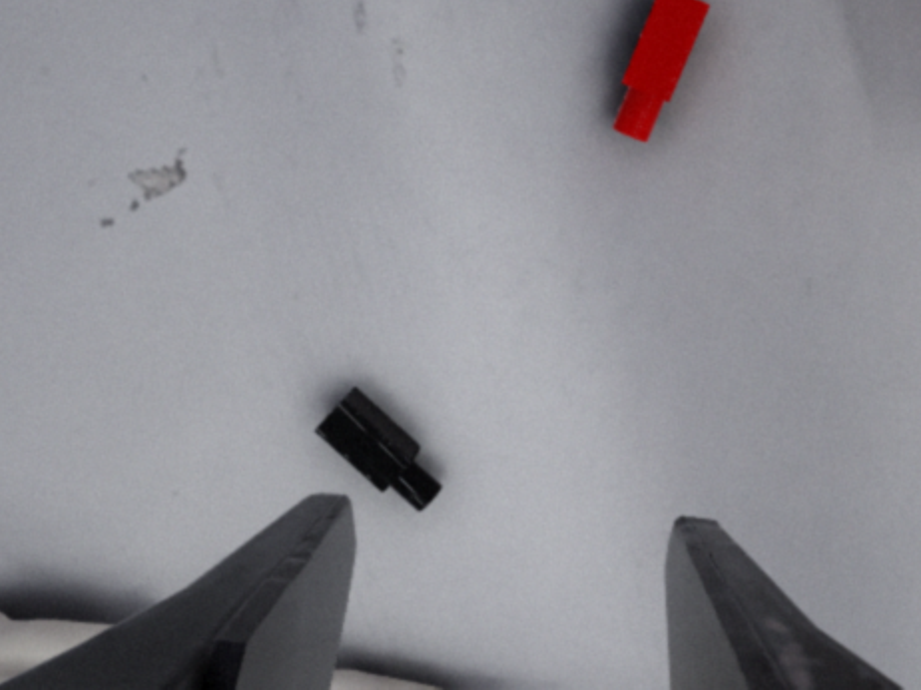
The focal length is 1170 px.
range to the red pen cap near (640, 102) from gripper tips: 14.9 centimetres
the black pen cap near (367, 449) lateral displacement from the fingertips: 4.2 centimetres left
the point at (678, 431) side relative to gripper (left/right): right
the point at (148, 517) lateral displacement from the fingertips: 10.3 centimetres left
